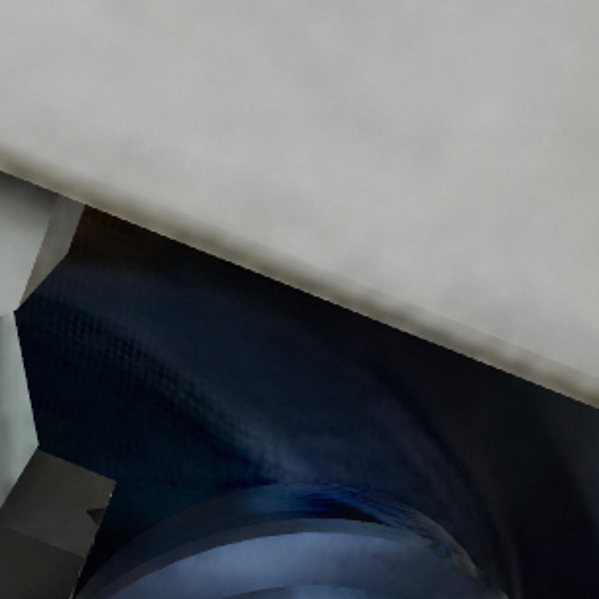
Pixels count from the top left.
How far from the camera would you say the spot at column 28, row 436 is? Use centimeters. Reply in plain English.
The spot at column 28, row 436 has a depth from the camera of 13.1 cm.

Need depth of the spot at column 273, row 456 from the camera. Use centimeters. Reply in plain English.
The spot at column 273, row 456 is at a depth of 14.3 cm.

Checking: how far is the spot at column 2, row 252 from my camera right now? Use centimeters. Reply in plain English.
Looking through the camera, the spot at column 2, row 252 is about 11.0 cm away.

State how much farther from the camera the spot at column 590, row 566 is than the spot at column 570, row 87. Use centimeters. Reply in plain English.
Compared with the spot at column 570, row 87, the spot at column 590, row 566 is farther from the lens by 6.0 cm.

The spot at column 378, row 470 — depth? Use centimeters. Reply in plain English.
The spot at column 378, row 470 is at a depth of 14.4 cm.

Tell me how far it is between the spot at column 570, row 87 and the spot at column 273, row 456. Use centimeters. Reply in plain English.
The Euclidean distance from the spot at column 570, row 87 to the spot at column 273, row 456 measures 5.8 cm.

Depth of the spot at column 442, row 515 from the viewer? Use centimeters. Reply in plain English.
The spot at column 442, row 515 sits 14.5 cm from the camera.

